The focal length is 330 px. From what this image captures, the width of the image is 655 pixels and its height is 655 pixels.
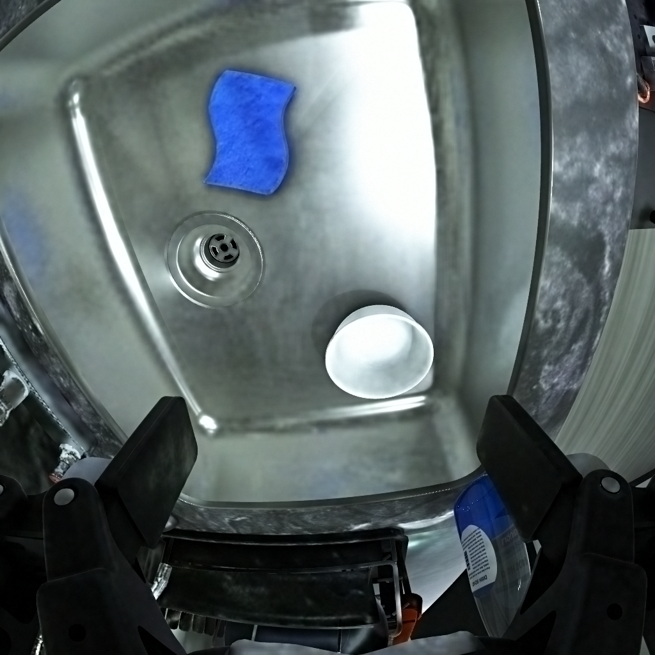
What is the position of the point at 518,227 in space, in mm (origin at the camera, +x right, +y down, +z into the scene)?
(141, -74, 206)

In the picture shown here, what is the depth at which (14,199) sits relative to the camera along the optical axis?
0.170 m

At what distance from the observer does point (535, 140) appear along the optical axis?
15.4cm

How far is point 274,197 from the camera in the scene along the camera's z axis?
0.301 m

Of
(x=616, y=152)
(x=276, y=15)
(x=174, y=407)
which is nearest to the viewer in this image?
(x=174, y=407)

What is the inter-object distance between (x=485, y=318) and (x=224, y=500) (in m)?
0.386

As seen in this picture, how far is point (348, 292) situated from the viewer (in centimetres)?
35.9

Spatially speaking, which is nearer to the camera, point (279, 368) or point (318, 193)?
point (318, 193)

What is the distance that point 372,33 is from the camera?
20.5 centimetres

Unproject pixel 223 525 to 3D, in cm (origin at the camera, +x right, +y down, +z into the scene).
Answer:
(-15.2, 29.0, 40.3)

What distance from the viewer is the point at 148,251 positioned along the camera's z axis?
323 millimetres

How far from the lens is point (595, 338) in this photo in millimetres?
217

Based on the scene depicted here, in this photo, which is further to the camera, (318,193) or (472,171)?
(318,193)

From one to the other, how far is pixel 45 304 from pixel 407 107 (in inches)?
14.55

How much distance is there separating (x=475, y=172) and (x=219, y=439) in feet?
1.566

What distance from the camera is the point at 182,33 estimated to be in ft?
0.629

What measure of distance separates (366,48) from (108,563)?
0.342 meters

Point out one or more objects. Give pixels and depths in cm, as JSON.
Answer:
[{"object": "blue sponge", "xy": [237, 128], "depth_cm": 24.1}, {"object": "black dish rack", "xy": [277, 600], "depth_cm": 34.0}, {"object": "white bowl", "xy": [386, 334], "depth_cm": 37.8}]
